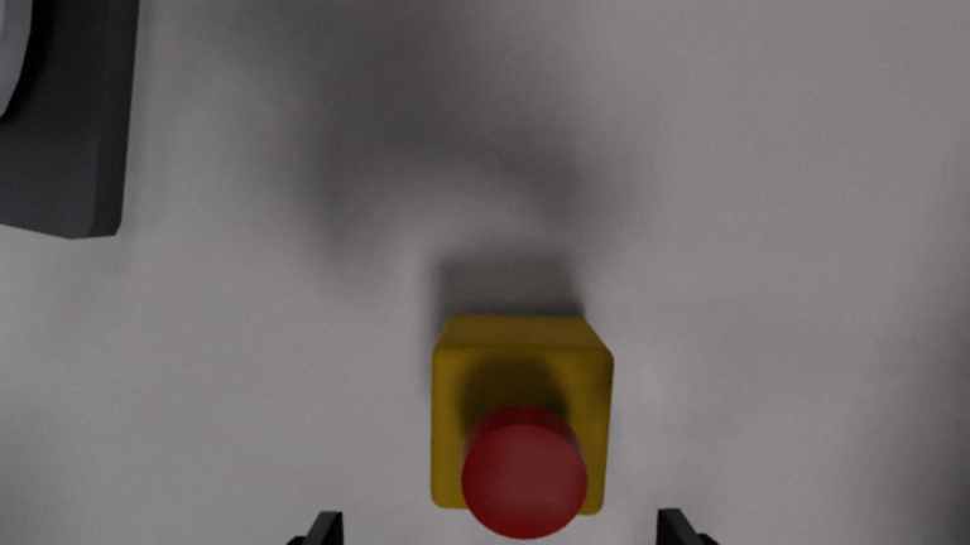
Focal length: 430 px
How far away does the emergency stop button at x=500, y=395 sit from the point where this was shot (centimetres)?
16.2
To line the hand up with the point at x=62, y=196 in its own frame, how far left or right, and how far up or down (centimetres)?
19.8 to the left, 10.2 up
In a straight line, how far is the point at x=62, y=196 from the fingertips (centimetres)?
23.5
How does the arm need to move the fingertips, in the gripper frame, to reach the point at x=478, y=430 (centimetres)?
0.7 to the left, 2.1 up, 1.1 forward
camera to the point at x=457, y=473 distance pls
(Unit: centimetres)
16.8
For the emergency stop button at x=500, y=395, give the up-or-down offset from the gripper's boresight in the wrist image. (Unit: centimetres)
2.5 up
